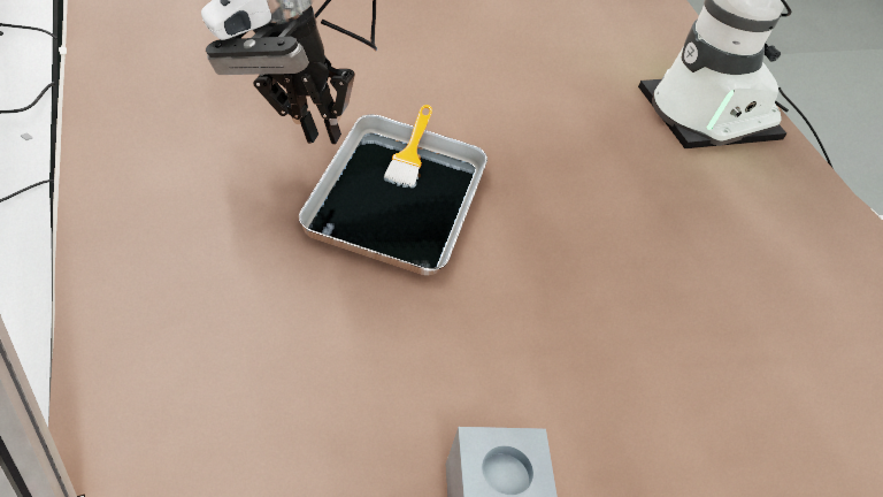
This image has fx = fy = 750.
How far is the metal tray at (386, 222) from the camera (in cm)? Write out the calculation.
True size ~ 20.7 cm
Opposite edges: (325, 169), (466, 216)
Apparent size = sqrt((466 - 325)**2 + (216 - 169)**2) = 149 px
Depth = focal length * true size / apparent size = 750 * 20.7 / 149 = 104.2 cm
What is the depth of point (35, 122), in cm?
105.8
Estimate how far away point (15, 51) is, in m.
1.156
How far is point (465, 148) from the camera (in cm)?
113.1
